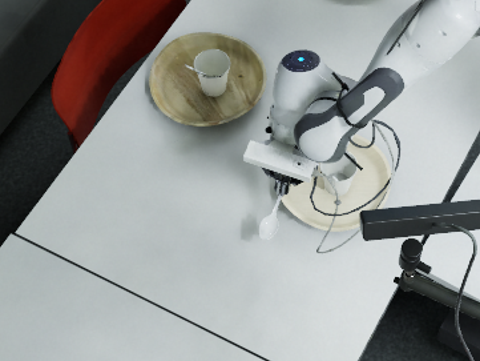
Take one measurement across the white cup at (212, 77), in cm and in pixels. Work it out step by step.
Actual size ≈ 10.3 cm
Opposite edges: (212, 49), (212, 95)
Apparent size = 95 - 49 = 46 px
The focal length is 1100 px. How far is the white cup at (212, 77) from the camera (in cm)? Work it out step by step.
Depth = focal length * actual size / apparent size = 1100 * 10.3 / 46 = 246.3 cm
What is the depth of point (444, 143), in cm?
245.0
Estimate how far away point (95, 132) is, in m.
2.39
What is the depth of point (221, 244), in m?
2.28
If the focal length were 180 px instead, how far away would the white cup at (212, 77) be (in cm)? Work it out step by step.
Depth = focal length * actual size / apparent size = 180 * 10.3 / 46 = 40.3 cm
